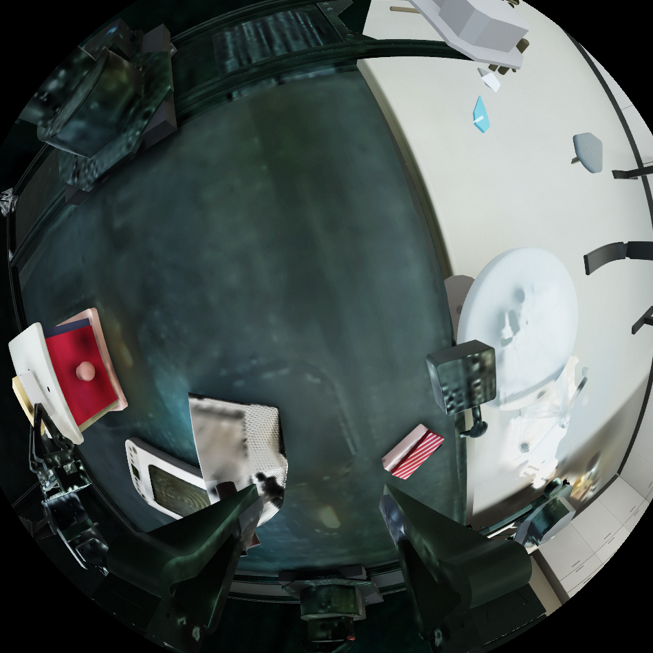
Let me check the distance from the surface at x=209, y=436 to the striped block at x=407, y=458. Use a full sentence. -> A straight line from the surface at x=209, y=436 to the striped block at x=407, y=458 would be 21.7 cm long.
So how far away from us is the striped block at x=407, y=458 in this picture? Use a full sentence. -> The z-distance from the camera to the striped block at x=407, y=458 is 26.1 cm.
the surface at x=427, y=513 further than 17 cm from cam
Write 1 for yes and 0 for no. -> 0
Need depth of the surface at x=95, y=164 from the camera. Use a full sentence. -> Measured from the camera, the surface at x=95, y=164 is 16.6 cm away.
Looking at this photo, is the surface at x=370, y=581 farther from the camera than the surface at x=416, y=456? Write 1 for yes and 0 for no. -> 1
